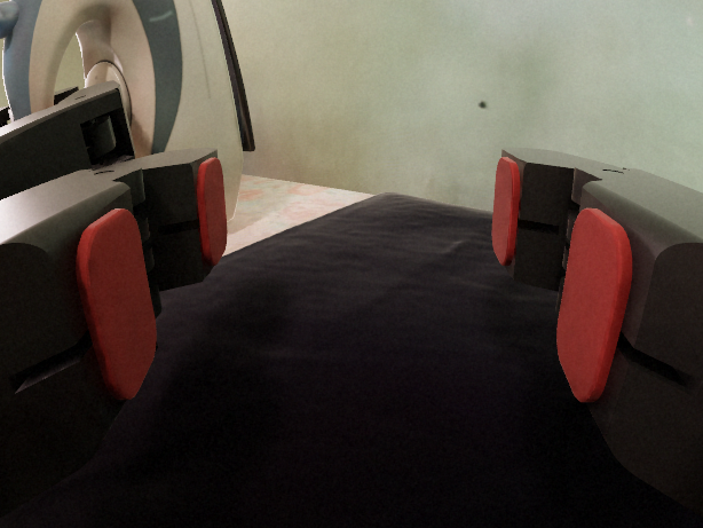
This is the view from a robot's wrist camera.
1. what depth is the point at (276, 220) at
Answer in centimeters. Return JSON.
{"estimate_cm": 34.3}
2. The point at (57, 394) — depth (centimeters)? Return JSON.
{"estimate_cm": 6.0}
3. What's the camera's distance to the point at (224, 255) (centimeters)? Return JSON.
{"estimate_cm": 28.0}
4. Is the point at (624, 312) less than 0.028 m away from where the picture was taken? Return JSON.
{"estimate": false}
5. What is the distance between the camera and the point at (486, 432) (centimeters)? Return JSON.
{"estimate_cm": 14.3}
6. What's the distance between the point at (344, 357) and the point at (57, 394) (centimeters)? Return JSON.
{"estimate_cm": 13.3}
